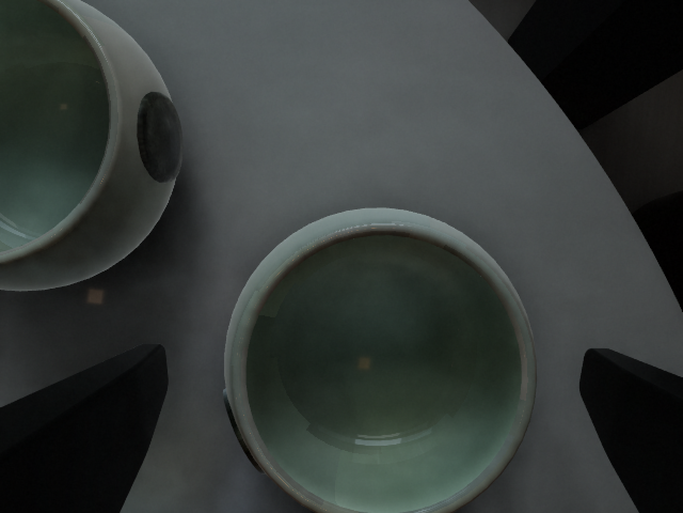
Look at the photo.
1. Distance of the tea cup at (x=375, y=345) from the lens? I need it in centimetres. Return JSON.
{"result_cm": 13.6}
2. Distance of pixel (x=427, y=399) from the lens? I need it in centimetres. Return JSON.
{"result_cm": 13.3}
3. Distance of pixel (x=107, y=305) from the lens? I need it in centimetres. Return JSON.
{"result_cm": 13.9}
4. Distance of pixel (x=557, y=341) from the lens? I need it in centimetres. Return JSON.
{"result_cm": 13.9}
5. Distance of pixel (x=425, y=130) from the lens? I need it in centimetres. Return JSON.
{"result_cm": 14.1}
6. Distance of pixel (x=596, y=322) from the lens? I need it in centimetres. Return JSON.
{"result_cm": 14.0}
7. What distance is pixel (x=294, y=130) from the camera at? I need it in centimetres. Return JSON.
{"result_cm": 14.1}
